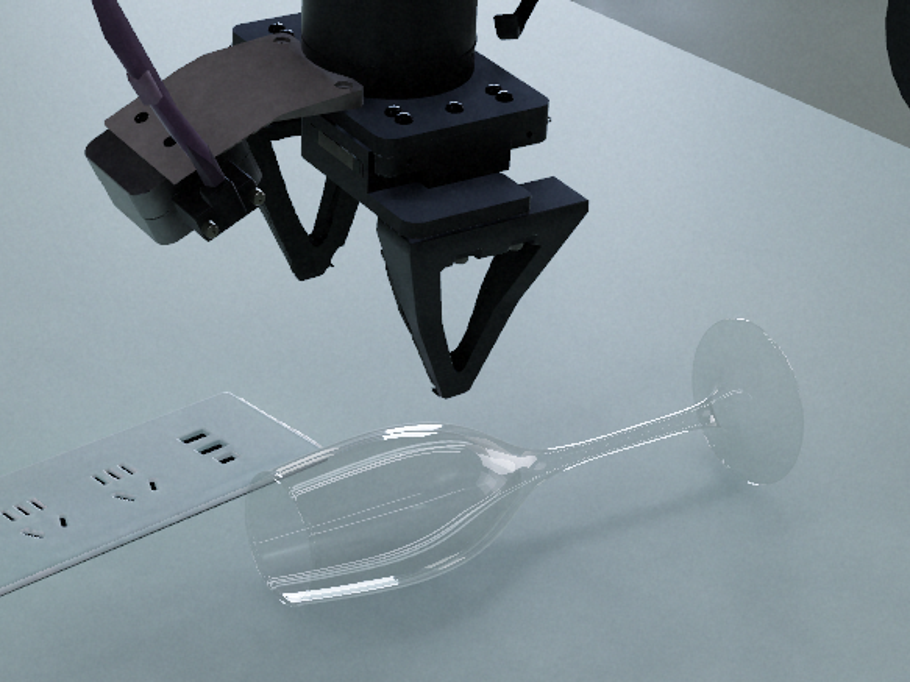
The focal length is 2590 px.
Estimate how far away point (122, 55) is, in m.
0.76
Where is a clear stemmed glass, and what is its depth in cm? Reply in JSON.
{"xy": [455, 476], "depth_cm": 92.0}
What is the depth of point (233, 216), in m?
0.81
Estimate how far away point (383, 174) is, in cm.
80.9
